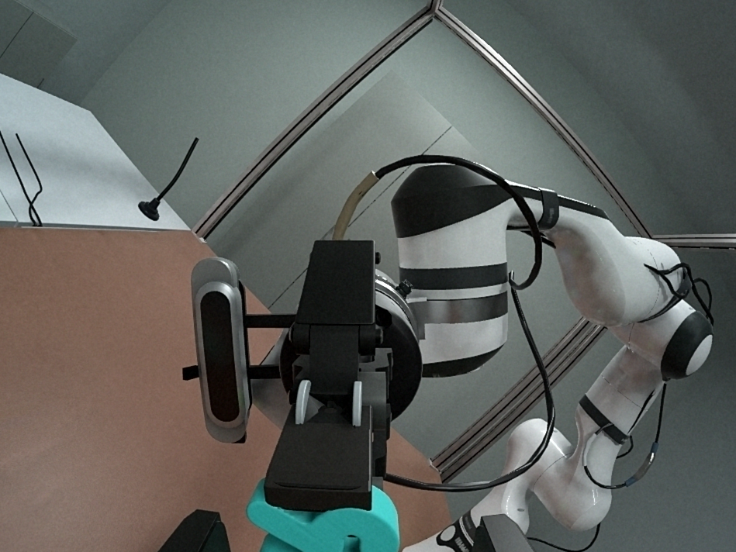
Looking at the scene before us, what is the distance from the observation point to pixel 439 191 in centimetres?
30.5

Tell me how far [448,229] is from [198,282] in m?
0.186

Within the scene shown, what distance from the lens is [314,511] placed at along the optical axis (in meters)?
0.074

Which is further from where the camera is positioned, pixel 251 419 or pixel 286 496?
pixel 251 419

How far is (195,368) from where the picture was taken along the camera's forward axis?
225mm

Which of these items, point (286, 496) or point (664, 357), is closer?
point (286, 496)

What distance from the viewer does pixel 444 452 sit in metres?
1.325

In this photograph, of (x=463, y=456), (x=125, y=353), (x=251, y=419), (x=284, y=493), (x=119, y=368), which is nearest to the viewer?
(x=284, y=493)

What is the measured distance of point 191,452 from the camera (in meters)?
0.525

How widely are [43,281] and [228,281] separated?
0.518 metres

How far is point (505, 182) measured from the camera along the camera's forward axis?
21.0 cm

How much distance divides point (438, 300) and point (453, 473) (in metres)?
1.261

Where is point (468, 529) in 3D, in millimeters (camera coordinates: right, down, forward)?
(181, 458, 622)

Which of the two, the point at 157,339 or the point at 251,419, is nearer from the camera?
the point at 157,339

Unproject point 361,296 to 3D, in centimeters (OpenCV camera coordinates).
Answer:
(-0.2, 0.6, 12.8)

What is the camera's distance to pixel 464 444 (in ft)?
4.290

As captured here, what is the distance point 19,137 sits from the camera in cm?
68.7

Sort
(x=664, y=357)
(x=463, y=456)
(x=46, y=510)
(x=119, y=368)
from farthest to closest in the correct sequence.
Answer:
(x=463, y=456)
(x=119, y=368)
(x=664, y=357)
(x=46, y=510)

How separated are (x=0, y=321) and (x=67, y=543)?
0.980 feet

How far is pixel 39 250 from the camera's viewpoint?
1.774 feet

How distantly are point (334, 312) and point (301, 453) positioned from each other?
0.157 feet

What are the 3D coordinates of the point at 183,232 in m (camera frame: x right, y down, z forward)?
(-0.594, -0.142, 1.216)

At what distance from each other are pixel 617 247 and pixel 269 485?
425 mm
